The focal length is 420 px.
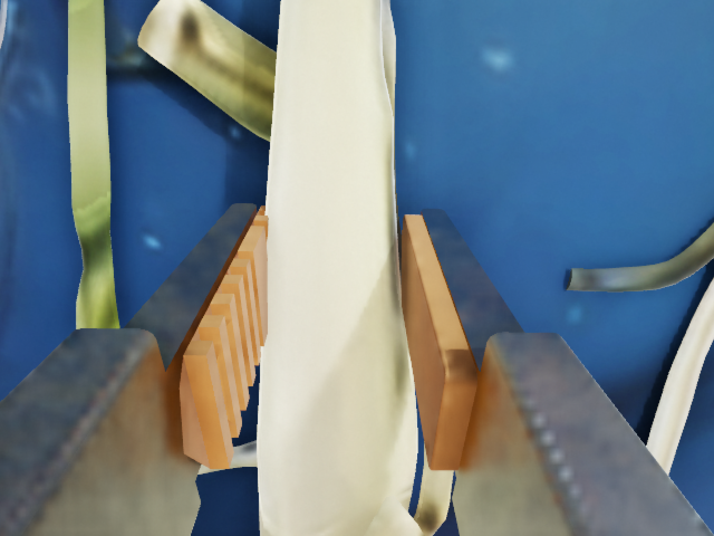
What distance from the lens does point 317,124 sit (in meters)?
0.06

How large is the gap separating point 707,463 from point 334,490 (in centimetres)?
11.3

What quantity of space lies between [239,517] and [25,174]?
0.10 metres

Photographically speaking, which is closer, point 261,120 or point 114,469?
point 114,469

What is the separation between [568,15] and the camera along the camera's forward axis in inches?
3.48

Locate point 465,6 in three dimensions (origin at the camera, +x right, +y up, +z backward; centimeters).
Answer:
(2.3, 5.5, -8.8)

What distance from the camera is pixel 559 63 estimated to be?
0.296ft

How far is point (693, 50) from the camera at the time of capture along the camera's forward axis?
9.0cm

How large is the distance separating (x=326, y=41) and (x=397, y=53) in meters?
0.03

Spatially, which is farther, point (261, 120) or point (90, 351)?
point (261, 120)

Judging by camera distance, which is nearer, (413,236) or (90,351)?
(90,351)

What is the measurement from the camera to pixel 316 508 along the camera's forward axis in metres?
0.07

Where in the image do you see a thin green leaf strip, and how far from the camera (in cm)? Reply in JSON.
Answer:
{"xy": [89, 134], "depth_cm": 9.0}

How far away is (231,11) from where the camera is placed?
0.289ft

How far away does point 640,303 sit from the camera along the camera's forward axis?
4.02 inches

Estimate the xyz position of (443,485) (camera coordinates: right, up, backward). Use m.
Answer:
(0.014, -0.035, -0.068)

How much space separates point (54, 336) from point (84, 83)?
58mm

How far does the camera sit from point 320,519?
6.6 centimetres
